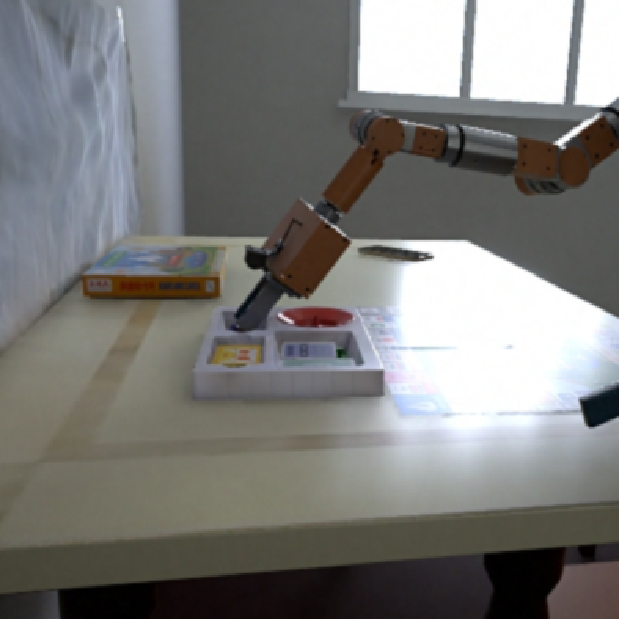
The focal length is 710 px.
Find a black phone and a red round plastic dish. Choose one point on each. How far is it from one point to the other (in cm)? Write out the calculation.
Black phone: pixel (396, 253), depth ≈ 157.1 cm
Red round plastic dish: pixel (310, 314), depth ≈ 96.1 cm
Gap across the image ≈ 17.2 cm
Depth gap = 157.1 − 96.1 = 61.0 cm
Total distance = √(gap across the image² + depth gap²) = √(17.2² + 61.0²) = 63.4 cm
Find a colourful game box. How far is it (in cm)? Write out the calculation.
Location: (189, 266)
Edges: (85, 272), (226, 272)
Apparent size = 226 − 85 = 141 px
Real size ≈ 21.2 cm
Depth = focal length × real size / apparent size = 710 × 21.2 / 141 = 106.8 cm
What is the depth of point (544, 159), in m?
1.000
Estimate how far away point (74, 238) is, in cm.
119.3
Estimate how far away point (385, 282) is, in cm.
131.8
